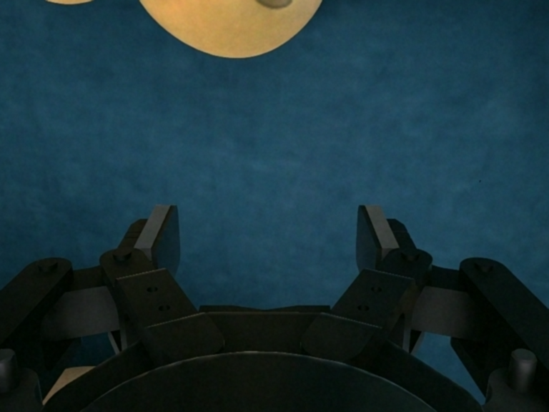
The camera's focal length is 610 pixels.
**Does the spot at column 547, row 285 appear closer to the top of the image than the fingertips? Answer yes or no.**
No

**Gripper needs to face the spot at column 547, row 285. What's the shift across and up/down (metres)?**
right 0.194; down 0.124

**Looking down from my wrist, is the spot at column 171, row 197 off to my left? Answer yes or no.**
Yes

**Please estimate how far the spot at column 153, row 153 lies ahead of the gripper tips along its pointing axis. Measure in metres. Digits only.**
0.215

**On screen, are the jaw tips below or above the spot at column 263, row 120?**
Below

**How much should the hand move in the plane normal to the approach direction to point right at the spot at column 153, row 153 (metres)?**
left 0.082; down 0.036

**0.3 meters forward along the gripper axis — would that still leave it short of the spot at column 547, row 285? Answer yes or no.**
No

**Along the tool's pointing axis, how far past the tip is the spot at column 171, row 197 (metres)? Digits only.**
0.219

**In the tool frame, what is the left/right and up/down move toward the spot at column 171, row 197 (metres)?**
left 0.072; down 0.070

